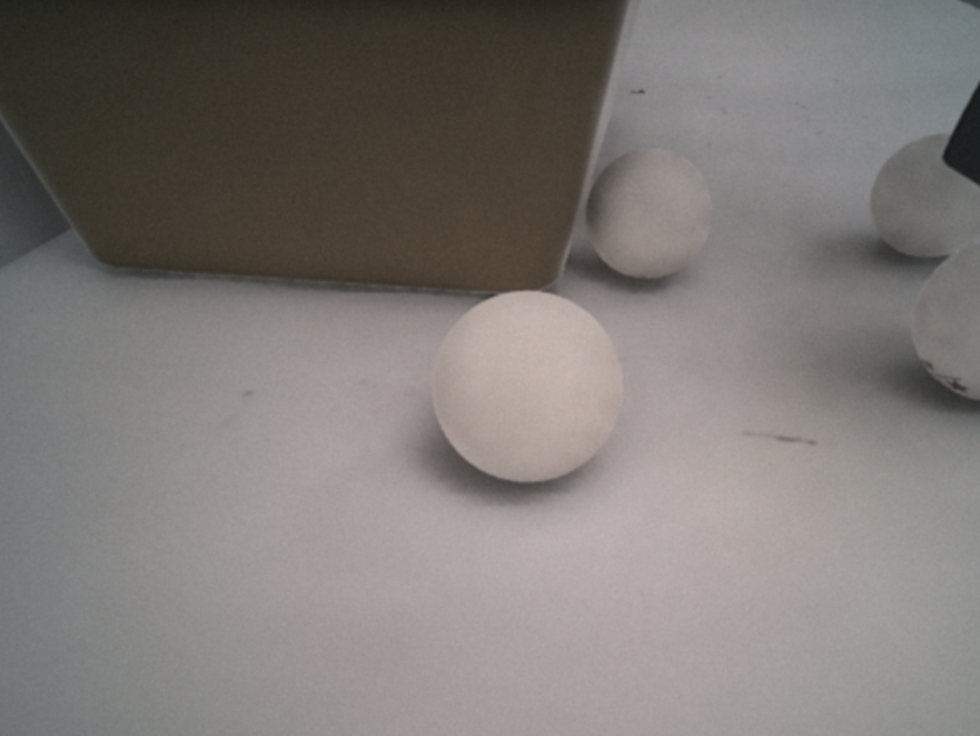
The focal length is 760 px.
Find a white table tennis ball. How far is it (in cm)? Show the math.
Location: (528, 417)
Opposite edges: (527, 291), (527, 481)
Size in the image = 481 - 291 = 190 px
True size ~ 3.8 cm
Depth = focal length * true size / size in the image = 760 * 3.8 / 190 = 15.2 cm
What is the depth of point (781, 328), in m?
0.227
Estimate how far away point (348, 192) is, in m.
0.221
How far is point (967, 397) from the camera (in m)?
0.197
